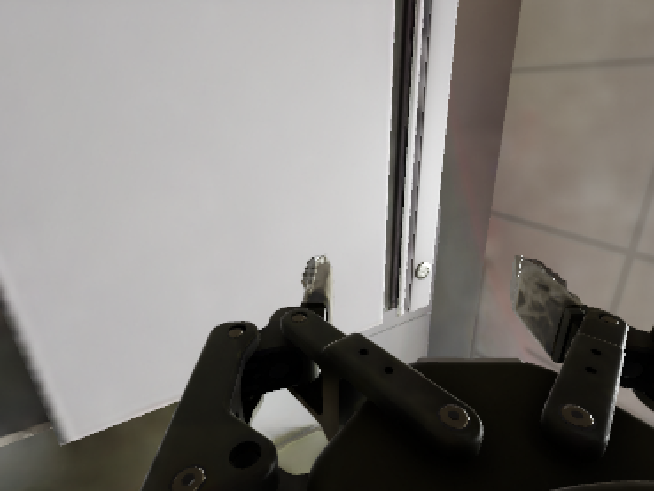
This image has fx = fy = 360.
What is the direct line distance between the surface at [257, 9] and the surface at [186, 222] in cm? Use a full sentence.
The distance from the surface at [257, 9] to the surface at [186, 222] is 14.0 centimetres.
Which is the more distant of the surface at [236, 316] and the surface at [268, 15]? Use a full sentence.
Of the surface at [236, 316] and the surface at [268, 15], the one farther from the camera is the surface at [236, 316].
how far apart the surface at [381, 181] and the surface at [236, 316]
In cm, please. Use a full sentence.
The direct distance between the surface at [381, 181] and the surface at [236, 316] works out to 16.3 centimetres.
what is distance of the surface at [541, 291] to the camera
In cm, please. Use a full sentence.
The camera is separated from the surface at [541, 291] by 13.4 centimetres.
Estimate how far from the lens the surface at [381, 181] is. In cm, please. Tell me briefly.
The surface at [381, 181] sits 31.1 centimetres from the camera.
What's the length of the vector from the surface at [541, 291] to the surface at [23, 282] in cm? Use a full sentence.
The Euclidean distance from the surface at [541, 291] to the surface at [23, 282] measures 26.6 centimetres.
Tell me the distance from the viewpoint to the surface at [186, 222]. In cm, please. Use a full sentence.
The camera is separated from the surface at [186, 222] by 24.7 centimetres.
